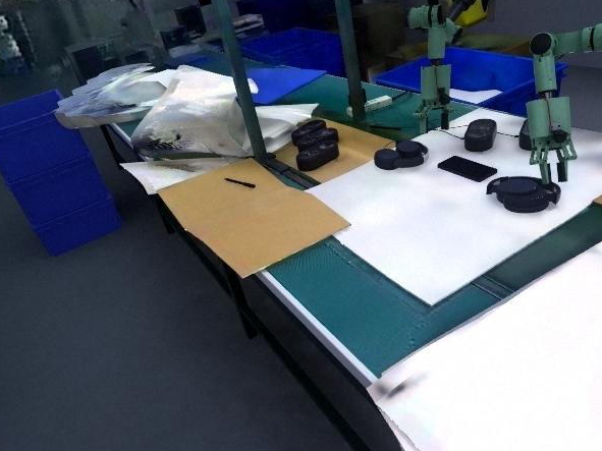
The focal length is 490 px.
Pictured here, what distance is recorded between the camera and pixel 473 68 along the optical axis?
2.451 m

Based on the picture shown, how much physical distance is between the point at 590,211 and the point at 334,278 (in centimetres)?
63.4

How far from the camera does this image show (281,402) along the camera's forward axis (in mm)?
1776

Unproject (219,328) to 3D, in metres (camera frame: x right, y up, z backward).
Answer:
(-0.366, -0.462, -2.192)

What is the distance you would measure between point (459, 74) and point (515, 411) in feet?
7.112

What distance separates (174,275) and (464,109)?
167.7cm

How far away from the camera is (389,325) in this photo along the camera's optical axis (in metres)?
0.988

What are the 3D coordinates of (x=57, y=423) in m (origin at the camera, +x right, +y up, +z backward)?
(-0.955, -0.775, -1.915)

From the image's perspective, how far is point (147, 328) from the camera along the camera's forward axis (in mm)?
2299

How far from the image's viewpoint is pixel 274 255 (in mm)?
1249

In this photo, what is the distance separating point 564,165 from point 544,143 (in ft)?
0.245

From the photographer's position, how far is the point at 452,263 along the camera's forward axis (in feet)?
3.615

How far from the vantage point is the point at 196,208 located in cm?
156.7

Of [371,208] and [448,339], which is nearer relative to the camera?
[448,339]

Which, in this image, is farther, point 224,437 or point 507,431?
point 224,437

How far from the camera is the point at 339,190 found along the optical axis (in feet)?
4.940

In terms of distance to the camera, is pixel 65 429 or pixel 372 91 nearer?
pixel 65 429
